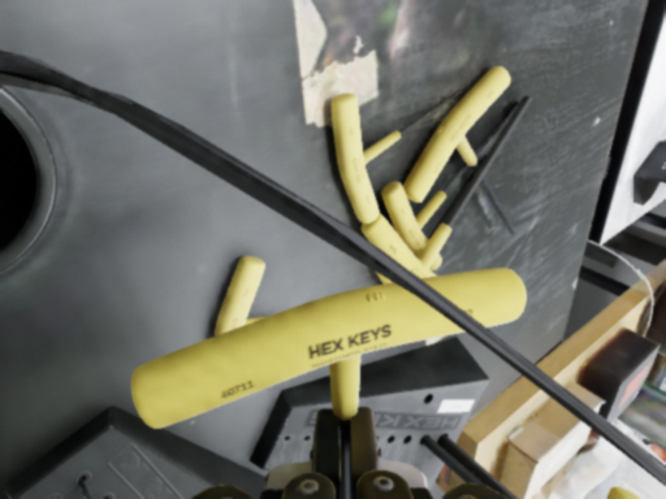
* **nearest to cam (the spot at pixel (x=117, y=422)|the spot at pixel (x=507, y=38)):** The spot at pixel (x=117, y=422)
* **nearest to cam (the spot at pixel (x=375, y=96)|the spot at pixel (x=561, y=37)):** The spot at pixel (x=375, y=96)
* **nearest to cam (the spot at pixel (x=368, y=434)|the medium yellow hex key at (x=380, y=229)):** The spot at pixel (x=368, y=434)
